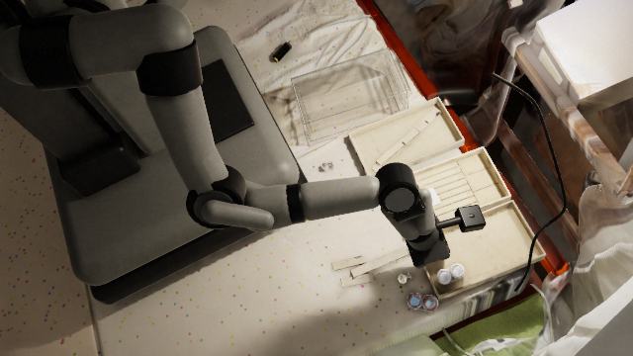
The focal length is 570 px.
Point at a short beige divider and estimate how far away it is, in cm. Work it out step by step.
Location: (351, 263)
Edge pixels: (332, 266), (364, 258)
Size in pixels = sqrt((364 - 332)^2 + (266 - 258)^2) = 33 px
Physical size: about 6.8 cm
Depth = focal length * physical size / size in pixels = 570 * 6.8 / 33 = 117.5 cm
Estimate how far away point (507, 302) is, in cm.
119.5
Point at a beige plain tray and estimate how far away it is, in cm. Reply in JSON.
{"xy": [376, 142], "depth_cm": 129.1}
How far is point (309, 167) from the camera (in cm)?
129.9
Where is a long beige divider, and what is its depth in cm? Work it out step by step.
Location: (422, 124)
Edge pixels: (417, 129), (438, 109)
Size in pixels = sqrt((438 - 417)^2 + (129 - 109)^2) = 29 px
Physical size: about 6.9 cm
Depth = focal length * physical size / size in pixels = 570 * 6.9 / 29 = 135.6 cm
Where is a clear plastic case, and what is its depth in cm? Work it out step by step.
Location: (348, 107)
Edge pixels: (299, 110), (401, 78)
Size in pixels = sqrt((401 - 299)^2 + (110 - 78)^2) = 107 px
Physical size: about 23.9 cm
Depth = focal length * physical size / size in pixels = 570 * 23.9 / 107 = 127.3 cm
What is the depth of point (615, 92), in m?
0.943
